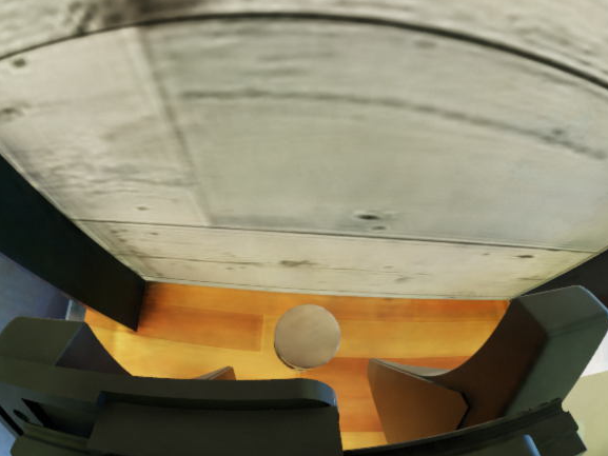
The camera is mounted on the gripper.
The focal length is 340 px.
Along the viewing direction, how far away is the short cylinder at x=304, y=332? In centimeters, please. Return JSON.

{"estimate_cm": 14.0}

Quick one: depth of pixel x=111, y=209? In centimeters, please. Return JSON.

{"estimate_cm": 14.7}

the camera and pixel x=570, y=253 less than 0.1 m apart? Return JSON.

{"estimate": false}

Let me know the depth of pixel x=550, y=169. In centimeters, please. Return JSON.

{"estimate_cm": 9.8}

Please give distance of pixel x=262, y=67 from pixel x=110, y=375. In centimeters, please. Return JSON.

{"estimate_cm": 7.1}

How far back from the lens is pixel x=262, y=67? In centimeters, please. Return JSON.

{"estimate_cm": 7.4}

